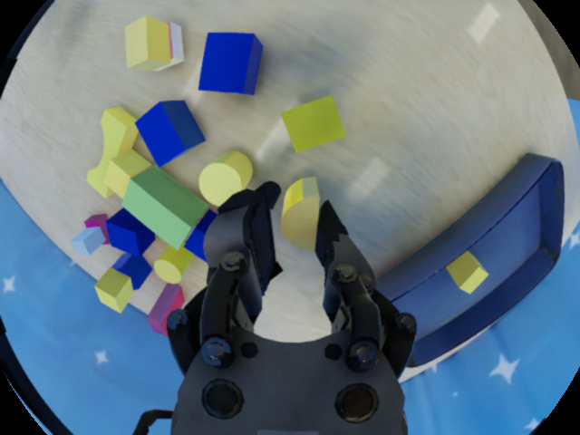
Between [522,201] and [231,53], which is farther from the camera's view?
[522,201]

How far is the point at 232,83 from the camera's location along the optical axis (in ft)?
0.342

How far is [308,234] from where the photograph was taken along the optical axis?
0.122 metres

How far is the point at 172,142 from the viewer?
0.390 ft

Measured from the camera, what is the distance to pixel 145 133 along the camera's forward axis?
116 millimetres

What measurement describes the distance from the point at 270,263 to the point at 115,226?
14.6 centimetres

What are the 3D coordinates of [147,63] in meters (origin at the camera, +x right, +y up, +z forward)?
(-0.085, 0.091, 0.092)

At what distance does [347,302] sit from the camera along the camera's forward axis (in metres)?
0.075

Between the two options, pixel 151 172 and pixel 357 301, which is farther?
pixel 151 172

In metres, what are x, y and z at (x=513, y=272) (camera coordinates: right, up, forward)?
(0.313, -0.077, 0.197)

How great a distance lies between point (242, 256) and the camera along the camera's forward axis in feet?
0.260

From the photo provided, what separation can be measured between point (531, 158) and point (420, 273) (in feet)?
0.533

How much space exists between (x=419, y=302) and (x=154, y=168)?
11.80 inches

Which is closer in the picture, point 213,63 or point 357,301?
point 357,301

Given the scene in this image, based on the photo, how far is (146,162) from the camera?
156mm

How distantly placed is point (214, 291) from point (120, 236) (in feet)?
0.511

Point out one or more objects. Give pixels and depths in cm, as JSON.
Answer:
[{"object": "yellow block", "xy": [148, 33], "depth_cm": 7.8}, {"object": "yellow half cylinder", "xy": [295, 231], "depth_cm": 12.2}, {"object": "dark blue cube", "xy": [225, 58], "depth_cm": 9.7}, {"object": "blue block", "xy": [130, 265], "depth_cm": 18.9}]

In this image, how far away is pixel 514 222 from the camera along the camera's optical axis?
162mm
